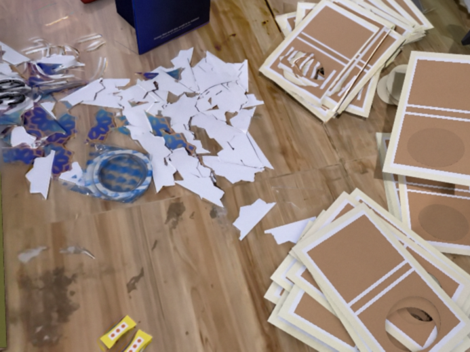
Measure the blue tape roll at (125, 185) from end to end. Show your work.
True size ~ 12.2 cm
Edges: (84, 168), (151, 181)
Apparent size = sqrt((151 - 84)**2 + (181 - 168)**2) = 68 px
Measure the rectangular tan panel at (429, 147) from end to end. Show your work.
True size ~ 9.6 cm
Edges: (407, 147), (464, 147)
Apparent size = 464 - 407 = 57 px
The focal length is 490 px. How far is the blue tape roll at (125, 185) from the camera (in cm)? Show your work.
Distance = focal length * true size / apparent size = 490 * 12.2 / 68 = 87.9 cm
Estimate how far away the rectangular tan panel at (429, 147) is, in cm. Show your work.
Distance = focal length * true size / apparent size = 490 * 9.6 / 57 = 82.5 cm
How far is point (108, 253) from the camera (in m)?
0.772
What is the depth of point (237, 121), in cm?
97.2
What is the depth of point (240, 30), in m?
1.140
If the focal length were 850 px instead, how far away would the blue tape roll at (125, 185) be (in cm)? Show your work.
Distance = focal length * true size / apparent size = 850 * 12.2 / 68 = 152.5 cm
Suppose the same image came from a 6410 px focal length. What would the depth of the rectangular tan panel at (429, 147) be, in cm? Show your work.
Distance = focal length * true size / apparent size = 6410 * 9.6 / 57 = 1079.6 cm
